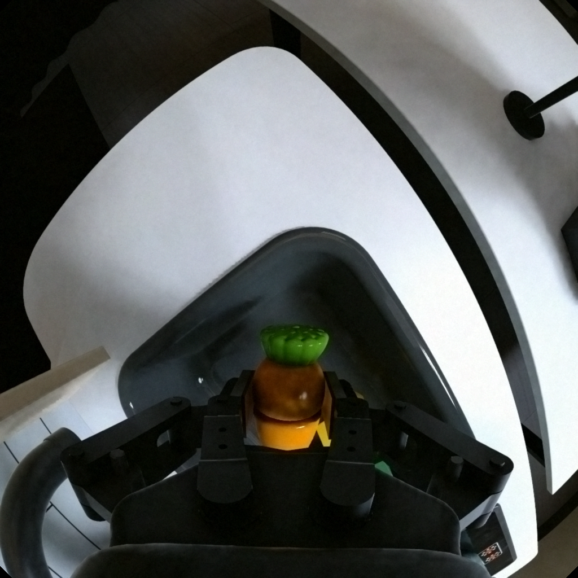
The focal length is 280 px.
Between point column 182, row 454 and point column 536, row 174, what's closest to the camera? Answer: point column 182, row 454
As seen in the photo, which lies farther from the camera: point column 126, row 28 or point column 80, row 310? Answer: point column 126, row 28
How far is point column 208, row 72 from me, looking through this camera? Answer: 125 millimeters
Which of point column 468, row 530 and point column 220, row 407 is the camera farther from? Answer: point column 468, row 530
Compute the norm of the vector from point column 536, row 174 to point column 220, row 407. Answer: 408 millimeters
